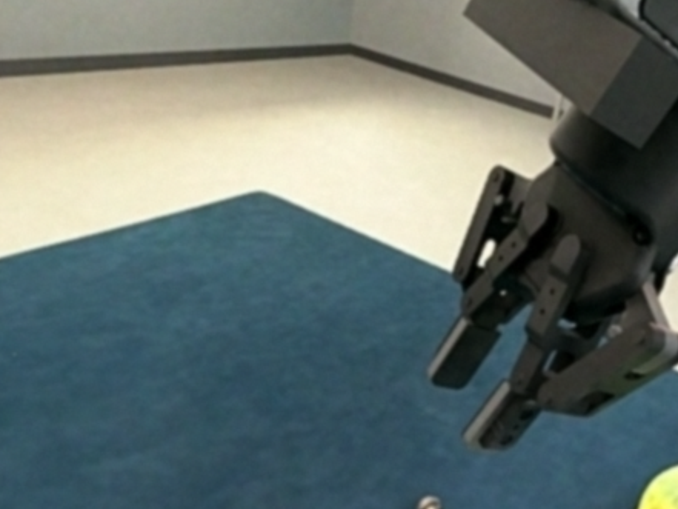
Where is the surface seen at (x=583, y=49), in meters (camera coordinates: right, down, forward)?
(0.072, -0.060, 0.196)

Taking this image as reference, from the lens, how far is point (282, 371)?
0.527 metres

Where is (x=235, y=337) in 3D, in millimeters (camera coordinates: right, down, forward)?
(-75, 67, 566)

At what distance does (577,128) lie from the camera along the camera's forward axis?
246 mm

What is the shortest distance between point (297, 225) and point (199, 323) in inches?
8.55

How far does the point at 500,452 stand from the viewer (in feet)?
1.477

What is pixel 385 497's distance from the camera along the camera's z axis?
1.352 feet

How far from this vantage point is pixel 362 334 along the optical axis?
0.579 meters

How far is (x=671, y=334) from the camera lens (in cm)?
22.6

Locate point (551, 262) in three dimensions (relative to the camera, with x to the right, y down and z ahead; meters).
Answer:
(0.085, 0.003, 0.264)

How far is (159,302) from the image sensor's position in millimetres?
608

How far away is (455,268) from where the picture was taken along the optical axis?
12.90 inches

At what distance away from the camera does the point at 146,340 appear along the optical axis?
55.6cm
